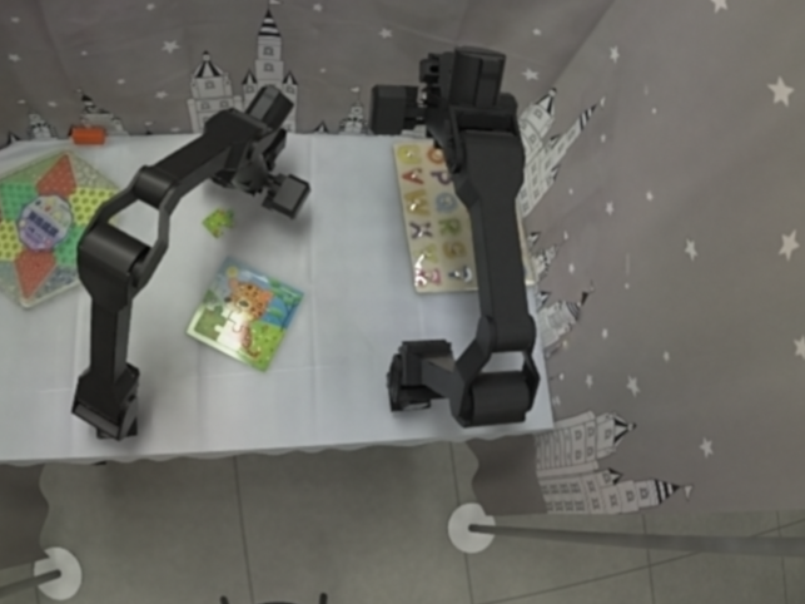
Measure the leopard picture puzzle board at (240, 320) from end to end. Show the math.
Actual span ≈ 14.3 cm
Endpoints: (224, 353), (264, 274)
Span in pixels = √((264 − 224)² + (353 − 274)²) = 89 px
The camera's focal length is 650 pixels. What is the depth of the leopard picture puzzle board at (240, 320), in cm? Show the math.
Depth = focal length × actual span / span in pixels = 650 × 14.3 / 89 = 104.4 cm
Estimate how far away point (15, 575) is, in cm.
140.3
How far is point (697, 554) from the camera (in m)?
1.986
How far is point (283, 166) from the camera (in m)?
1.056
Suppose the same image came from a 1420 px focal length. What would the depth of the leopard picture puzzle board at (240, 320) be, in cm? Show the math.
Depth = focal length × actual span / span in pixels = 1420 × 14.3 / 89 = 228.2 cm
